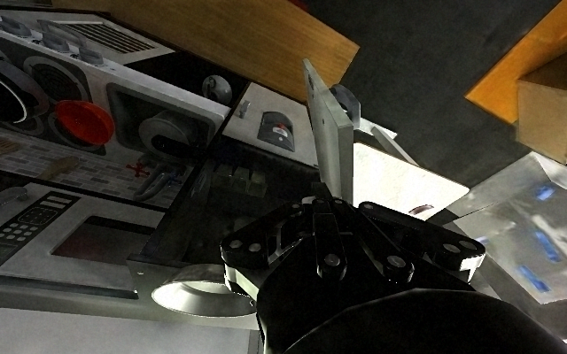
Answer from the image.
Comparing the red bowl at [90, 115] and point [303, 233], the smaller distance from the camera belongs to point [303, 233].
The depth gap between point [84, 301] and the farther point [160, 101] is 154mm.
Point [19, 203] sits 303mm from the camera.
Comparing how far point [18, 285] and point [63, 179] are from the camera, the nearer is point [18, 285].
